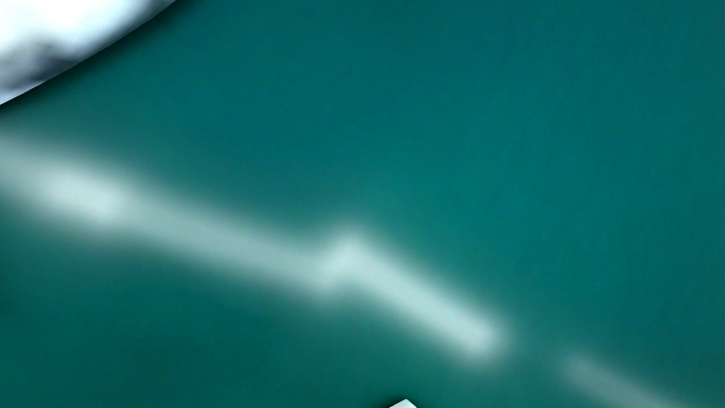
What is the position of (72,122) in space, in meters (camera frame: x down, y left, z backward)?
(-0.028, 0.099, -0.187)

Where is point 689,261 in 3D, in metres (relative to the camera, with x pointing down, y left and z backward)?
(0.029, -0.165, -0.276)

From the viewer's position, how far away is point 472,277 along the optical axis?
0.236 m

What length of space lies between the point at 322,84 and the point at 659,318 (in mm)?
201

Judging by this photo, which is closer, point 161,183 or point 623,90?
point 161,183

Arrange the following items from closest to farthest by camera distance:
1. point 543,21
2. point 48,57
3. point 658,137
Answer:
point 48,57
point 543,21
point 658,137

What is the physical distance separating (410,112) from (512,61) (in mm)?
56

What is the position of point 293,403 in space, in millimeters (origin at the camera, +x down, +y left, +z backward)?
(77, 27, -211)

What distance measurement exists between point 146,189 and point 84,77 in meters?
0.043

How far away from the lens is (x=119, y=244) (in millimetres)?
192

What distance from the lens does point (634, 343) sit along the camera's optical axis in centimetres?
26.5

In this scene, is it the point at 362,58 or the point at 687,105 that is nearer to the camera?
the point at 362,58

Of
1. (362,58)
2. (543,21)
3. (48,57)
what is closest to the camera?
(48,57)

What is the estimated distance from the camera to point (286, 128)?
0.210 m

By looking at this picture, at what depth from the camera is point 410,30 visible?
22.7cm

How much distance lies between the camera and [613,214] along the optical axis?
26.1 centimetres

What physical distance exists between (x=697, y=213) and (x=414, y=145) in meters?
0.160

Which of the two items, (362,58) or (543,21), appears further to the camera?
(543,21)

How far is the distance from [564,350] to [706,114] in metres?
0.143

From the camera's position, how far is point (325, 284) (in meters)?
0.215

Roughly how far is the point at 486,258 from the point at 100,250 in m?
0.153

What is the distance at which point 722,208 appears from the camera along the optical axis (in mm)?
283

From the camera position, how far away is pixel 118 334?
7.54 inches
